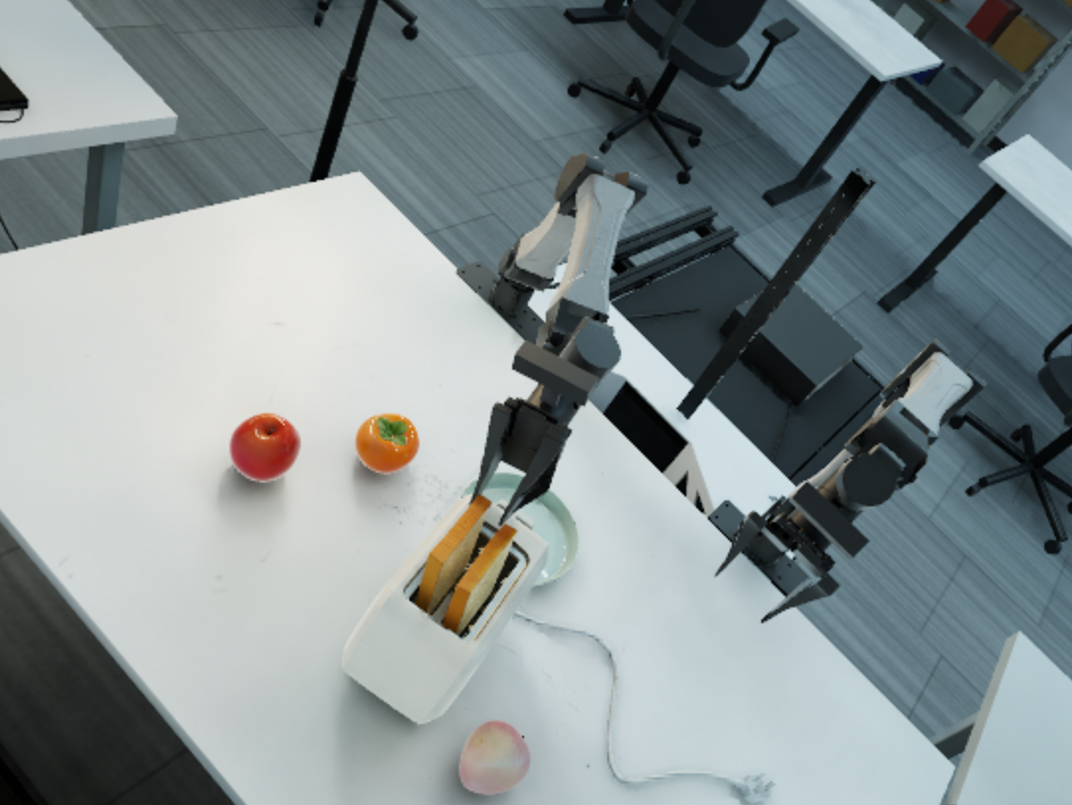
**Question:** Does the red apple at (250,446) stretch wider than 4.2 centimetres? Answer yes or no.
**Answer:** yes

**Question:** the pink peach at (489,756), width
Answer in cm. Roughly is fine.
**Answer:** 8 centimetres

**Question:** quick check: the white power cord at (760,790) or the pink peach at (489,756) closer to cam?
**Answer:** the pink peach

